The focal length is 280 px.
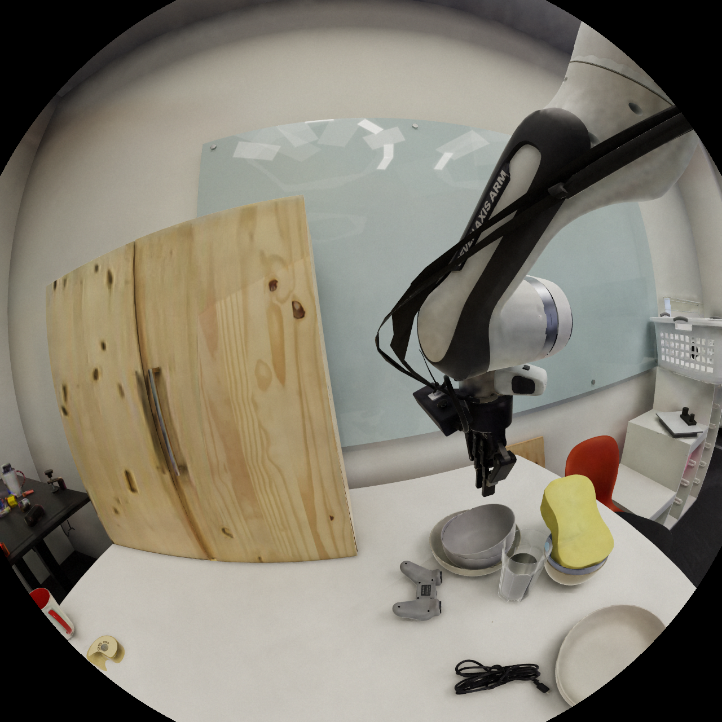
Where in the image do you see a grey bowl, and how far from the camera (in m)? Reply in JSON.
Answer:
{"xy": [477, 532], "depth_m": 0.557}

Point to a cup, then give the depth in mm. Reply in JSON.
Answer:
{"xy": [523, 583], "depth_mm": 325}

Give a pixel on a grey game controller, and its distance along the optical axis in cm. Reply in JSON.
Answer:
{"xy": [428, 589], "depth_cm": 41.5}

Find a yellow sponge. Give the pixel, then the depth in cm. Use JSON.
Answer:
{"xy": [576, 492], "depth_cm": 42.1}

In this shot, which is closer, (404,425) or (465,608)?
(465,608)

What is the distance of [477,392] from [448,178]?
896 millimetres

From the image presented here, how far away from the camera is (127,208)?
761 millimetres

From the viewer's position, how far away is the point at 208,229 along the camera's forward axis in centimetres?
46.5

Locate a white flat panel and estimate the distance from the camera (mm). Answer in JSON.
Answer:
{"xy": [670, 422], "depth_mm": 752}

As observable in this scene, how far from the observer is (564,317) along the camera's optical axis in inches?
9.08

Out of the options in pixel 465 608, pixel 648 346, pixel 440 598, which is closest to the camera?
pixel 465 608

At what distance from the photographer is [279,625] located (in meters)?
0.363

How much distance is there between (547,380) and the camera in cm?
97.1

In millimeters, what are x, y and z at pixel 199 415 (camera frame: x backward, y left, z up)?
(-501, 330, -112)

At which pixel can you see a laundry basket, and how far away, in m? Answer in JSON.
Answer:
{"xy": [672, 365], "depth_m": 0.819}

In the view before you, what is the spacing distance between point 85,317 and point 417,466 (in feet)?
3.778

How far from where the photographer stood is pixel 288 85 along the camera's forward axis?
766 millimetres

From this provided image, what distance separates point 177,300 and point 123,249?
0.223 m

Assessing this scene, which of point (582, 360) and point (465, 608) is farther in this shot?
point (582, 360)

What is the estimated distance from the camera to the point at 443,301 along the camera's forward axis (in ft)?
0.744

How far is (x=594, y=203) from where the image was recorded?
10.9 centimetres

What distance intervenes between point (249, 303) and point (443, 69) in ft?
5.018

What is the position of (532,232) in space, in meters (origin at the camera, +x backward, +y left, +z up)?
(-0.136, -0.105, 0.079)
